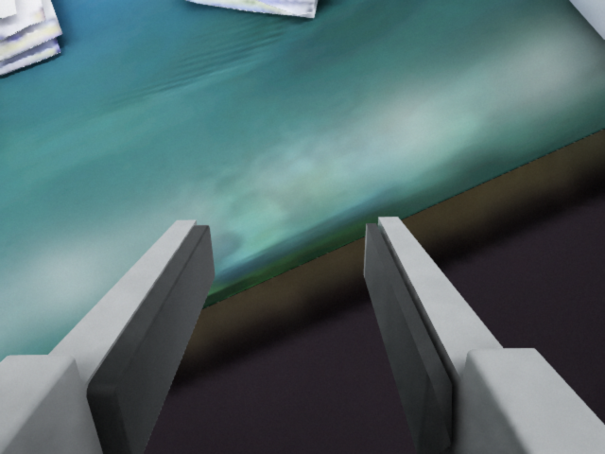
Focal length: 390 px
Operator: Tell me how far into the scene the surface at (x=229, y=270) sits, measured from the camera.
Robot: 22.2 cm
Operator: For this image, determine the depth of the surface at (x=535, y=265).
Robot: 95.5 cm
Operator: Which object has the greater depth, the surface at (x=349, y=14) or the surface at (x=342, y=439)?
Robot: the surface at (x=342, y=439)
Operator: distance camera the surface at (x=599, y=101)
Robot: 22.8 cm
